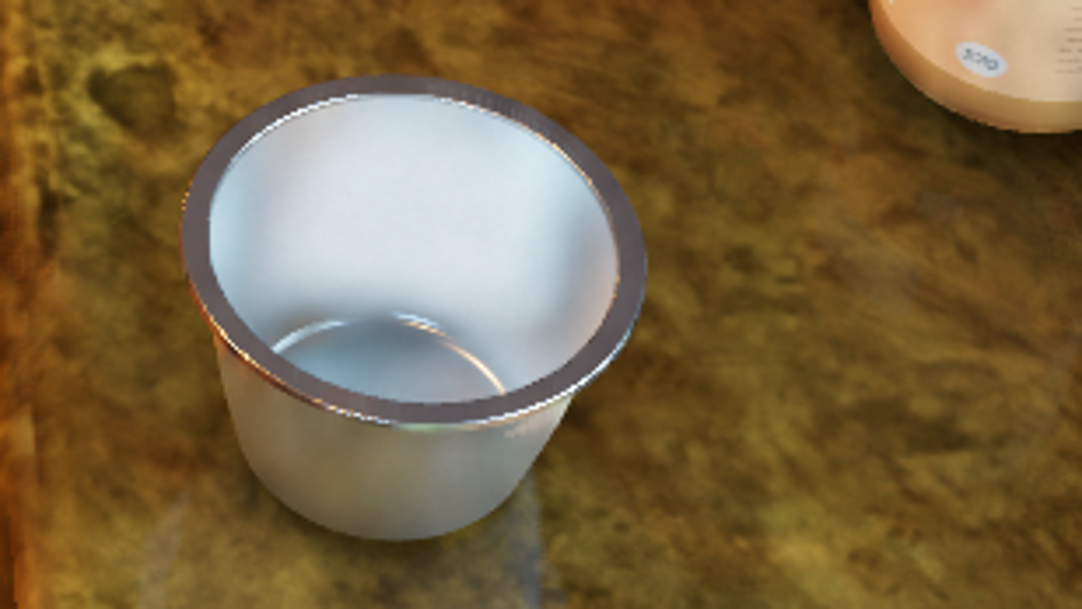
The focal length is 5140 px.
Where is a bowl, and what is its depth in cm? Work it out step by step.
Position in the image: (516, 281)
Edges: (353, 77), (496, 506)
Size in the image = sqrt((496 - 353)^2 + (506 - 77)^2) = 452 px
Physical size ≈ 9.0 cm
Distance from the camera = focal length * physical size / size in the image = 5140 * 9.0 / 452 = 102.3 cm
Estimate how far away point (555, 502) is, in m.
1.034
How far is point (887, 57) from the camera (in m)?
1.121
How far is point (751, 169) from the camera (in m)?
1.097
